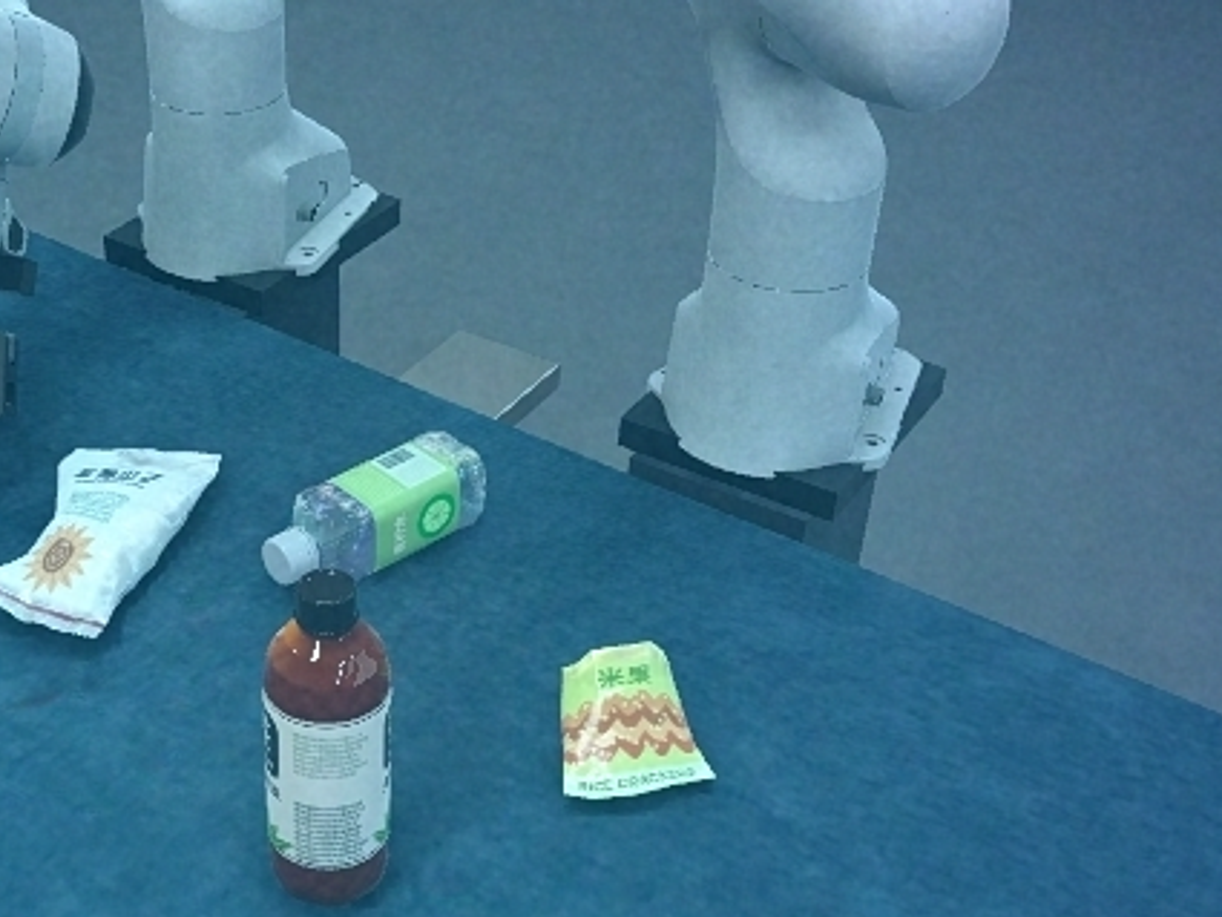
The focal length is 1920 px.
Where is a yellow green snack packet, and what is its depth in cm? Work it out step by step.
Pixel: (631, 702)
Edges: (609, 647), (640, 793)
Apparent size = sqrt((640 - 609)^2 + (793 - 647)^2) = 149 px
Physical size ≈ 9.0 cm
Distance from the camera = focal length * physical size / apparent size = 1920 * 9.0 / 149 = 116.0 cm
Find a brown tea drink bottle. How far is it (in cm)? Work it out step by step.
Pixel: (352, 679)
Edges: (265, 763), (391, 763)
Apparent size = 391 - 265 = 126 px
Physical size ≈ 6.6 cm
Distance from the camera = focal length * physical size / apparent size = 1920 * 6.6 / 126 = 100.6 cm
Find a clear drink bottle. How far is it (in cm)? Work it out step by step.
Pixel: (389, 504)
Edges: (372, 460), (416, 551)
Apparent size = sqrt((416 - 372)^2 + (551 - 460)^2) = 101 px
Physical size ≈ 6.9 cm
Distance from the camera = focal length * physical size / apparent size = 1920 * 6.9 / 101 = 131.2 cm
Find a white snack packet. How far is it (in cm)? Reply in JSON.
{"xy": [64, 564], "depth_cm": 125.4}
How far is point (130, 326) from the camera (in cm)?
156.6
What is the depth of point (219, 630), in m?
1.253
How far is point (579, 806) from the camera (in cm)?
112.2
